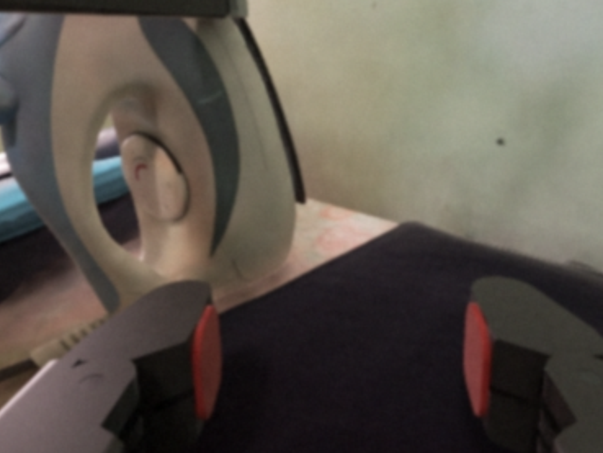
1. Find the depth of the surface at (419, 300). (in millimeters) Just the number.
280
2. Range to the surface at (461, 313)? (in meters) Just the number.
0.264
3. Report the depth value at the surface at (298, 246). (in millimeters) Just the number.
367
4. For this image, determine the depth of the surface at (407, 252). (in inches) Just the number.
13.2
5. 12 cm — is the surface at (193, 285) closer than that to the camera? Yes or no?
No
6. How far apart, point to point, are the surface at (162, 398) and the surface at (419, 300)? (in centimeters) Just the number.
18.7
